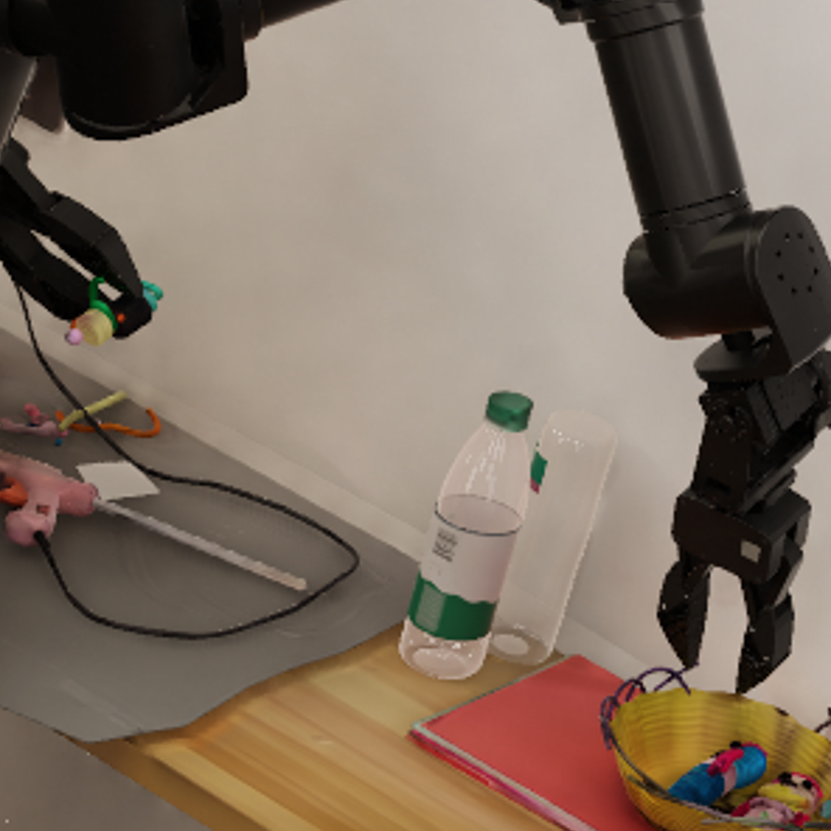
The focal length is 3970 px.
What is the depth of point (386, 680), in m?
2.970
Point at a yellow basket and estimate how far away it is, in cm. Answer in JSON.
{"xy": [647, 762], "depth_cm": 291.1}
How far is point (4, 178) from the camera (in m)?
2.894
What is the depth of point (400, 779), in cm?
284.5
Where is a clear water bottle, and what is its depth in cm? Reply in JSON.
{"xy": [444, 621], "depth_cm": 296.9}
